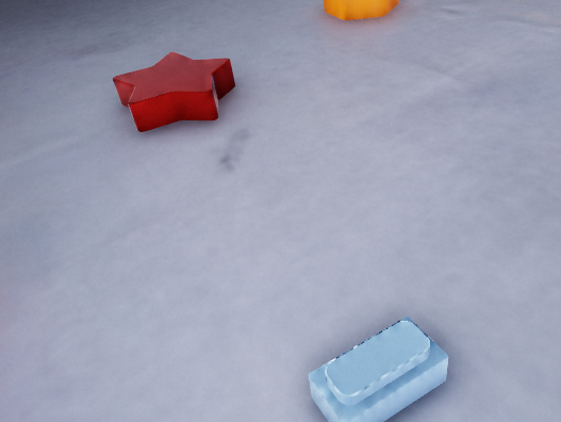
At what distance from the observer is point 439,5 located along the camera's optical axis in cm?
34.0

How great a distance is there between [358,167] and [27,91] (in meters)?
0.22

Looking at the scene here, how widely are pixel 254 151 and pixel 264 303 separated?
89 millimetres

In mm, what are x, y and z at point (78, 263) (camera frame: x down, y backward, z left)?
(19, -183, 72)

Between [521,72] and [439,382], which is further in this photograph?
[521,72]

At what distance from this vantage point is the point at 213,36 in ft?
1.15

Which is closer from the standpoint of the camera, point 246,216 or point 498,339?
point 498,339

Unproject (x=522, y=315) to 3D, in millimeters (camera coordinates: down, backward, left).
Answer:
(30, -139, -68)

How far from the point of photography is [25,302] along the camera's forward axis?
0.17 m

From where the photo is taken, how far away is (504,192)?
181 mm

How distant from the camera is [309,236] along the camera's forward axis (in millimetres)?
177

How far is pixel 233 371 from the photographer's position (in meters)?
0.14

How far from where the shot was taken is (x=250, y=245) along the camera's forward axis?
0.583 ft

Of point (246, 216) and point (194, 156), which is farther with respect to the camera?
point (194, 156)

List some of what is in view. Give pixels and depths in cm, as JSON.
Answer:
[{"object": "red star", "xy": [155, 99], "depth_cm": 24.7}, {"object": "light blue toy block", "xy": [364, 393], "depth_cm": 11.4}]

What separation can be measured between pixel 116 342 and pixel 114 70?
0.724ft

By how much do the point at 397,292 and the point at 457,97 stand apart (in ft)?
0.42

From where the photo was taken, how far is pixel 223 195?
203 millimetres
